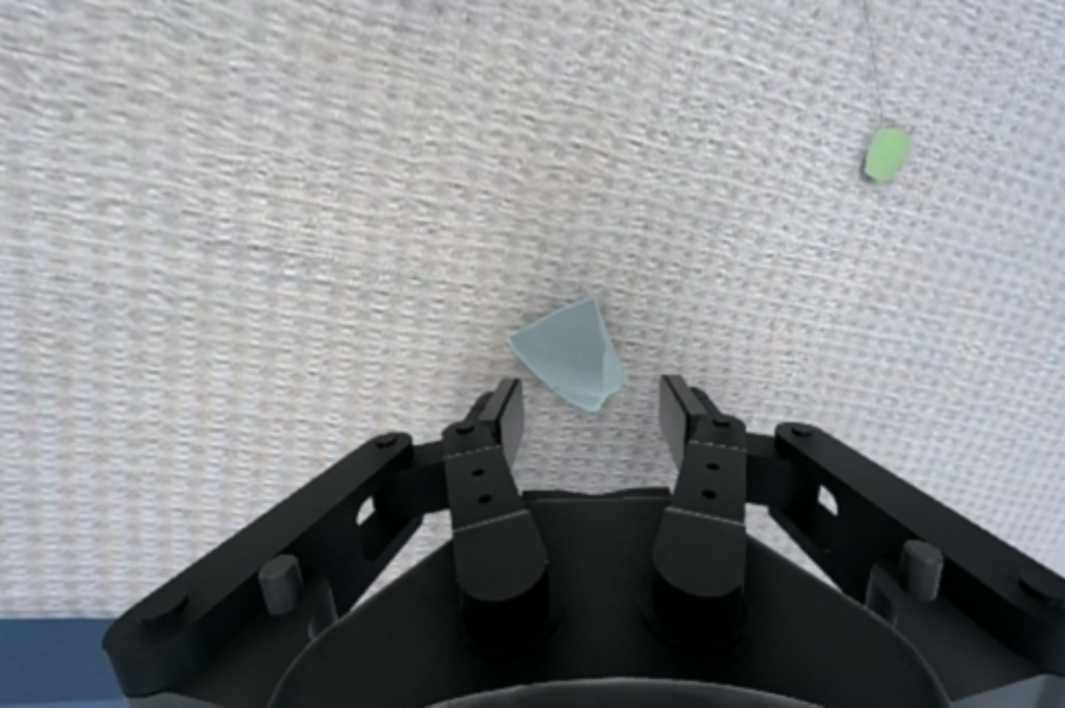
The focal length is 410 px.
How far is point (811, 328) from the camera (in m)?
0.217
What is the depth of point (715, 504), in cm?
6.9
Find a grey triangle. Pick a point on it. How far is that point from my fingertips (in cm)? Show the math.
Where the fingertips would meet: pixel (591, 405), depth ≈ 15.1 cm
Grey triangle: pixel (579, 377), depth ≈ 17.3 cm
Ahead = object depth - fingertip depth = 17.3 - 15.1 = 2.2 cm
Right of the fingertips ≈ -0.5 cm
Down from the fingertips ≈ -0.8 cm
Total distance = sqrt(ahead^2 + right^2 + down^2) = sqrt(2.2^2 + (-0.5)^2 + (-0.8)^2) = 2.4 cm
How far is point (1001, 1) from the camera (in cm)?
19.0
